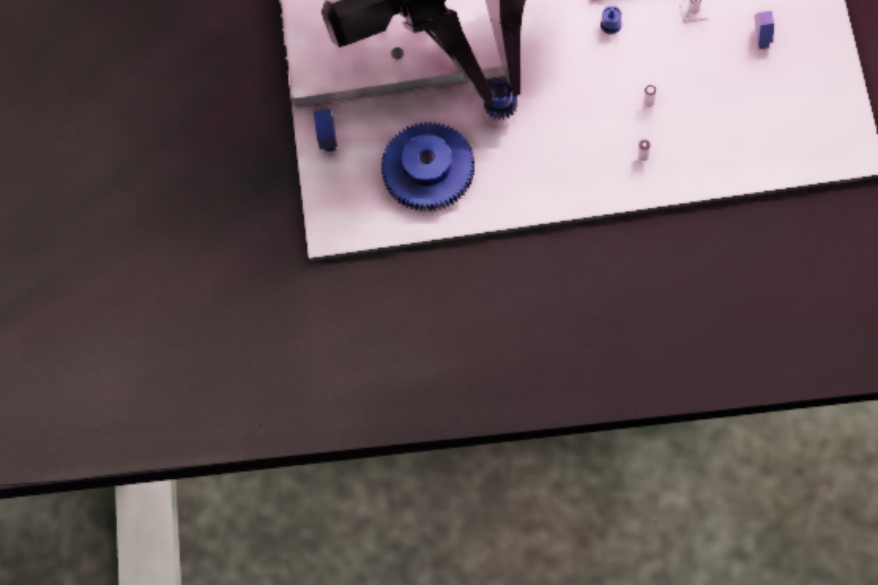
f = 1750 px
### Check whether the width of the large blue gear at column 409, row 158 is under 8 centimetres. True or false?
True.

